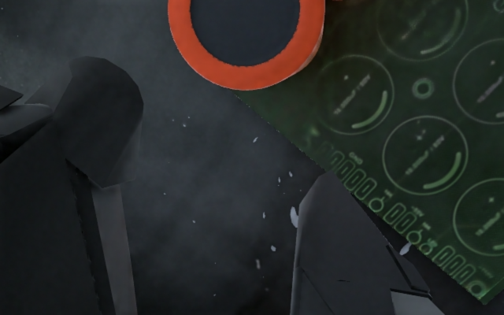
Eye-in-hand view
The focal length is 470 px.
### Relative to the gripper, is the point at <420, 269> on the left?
no

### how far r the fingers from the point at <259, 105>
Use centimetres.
10.4

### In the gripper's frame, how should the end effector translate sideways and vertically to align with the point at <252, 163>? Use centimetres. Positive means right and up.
(0.4, -4.7)

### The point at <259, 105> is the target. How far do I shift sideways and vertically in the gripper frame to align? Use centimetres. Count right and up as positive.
(0.7, -2.4)

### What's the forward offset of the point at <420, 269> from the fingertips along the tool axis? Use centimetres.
7.3

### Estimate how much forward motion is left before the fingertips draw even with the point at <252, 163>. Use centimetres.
9.5

